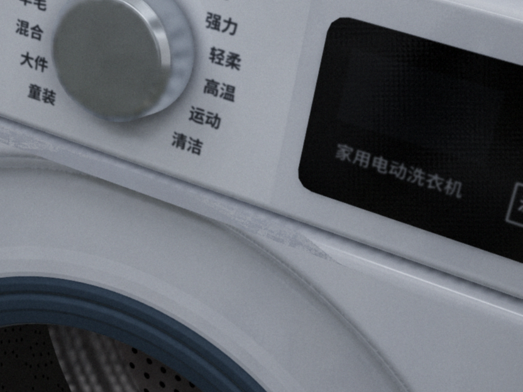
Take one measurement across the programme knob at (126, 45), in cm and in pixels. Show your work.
Physical size: about 6.5 cm
Endpoints: (54, 70), (189, 25)
Size in the image = sqrt((189 - 54)^2 + (70 - 25)^2) = 142 px
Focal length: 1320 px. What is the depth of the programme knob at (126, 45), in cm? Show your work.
Distance = focal length * physical size / size in the image = 1320 * 6.5 / 142 = 60.4 cm
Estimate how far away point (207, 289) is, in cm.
64.6
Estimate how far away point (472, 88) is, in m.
0.532
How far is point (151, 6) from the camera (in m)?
0.571
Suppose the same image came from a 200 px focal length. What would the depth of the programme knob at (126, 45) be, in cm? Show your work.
Distance = focal length * physical size / size in the image = 200 * 6.5 / 142 = 9.2 cm
